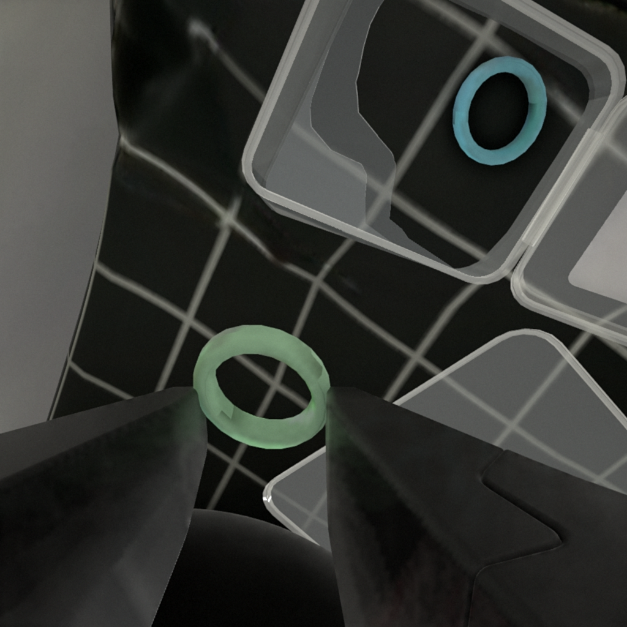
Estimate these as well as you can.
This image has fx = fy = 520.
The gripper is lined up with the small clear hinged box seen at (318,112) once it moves 0.7 cm to the right and 4.1 cm up.
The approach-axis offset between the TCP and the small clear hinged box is 5.6 cm.
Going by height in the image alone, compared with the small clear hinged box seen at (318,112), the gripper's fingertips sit lower.
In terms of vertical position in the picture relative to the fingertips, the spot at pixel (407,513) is further down.
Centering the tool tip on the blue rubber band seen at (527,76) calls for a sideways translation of 4.7 cm to the right.
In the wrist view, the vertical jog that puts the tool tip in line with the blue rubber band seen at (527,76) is 4.8 cm up.
